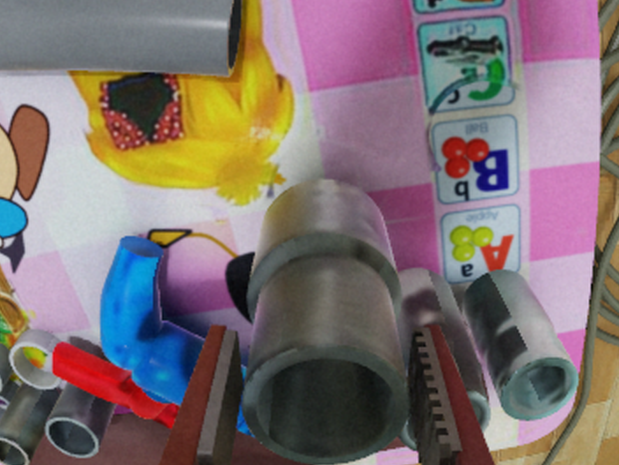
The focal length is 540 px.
Prompt: How far back from the lens is the blue plastic valve (centimeters)?
Response: approximately 21.4 centimetres

Prompt: How far back from the lens is the gray pipe near column 81, row 9 (centimeters)?
Response: approximately 14.0 centimetres

Prompt: How far back from the lens is the large gray coupling near column 350, row 296 (centimeters)?
Response: approximately 12.4 centimetres

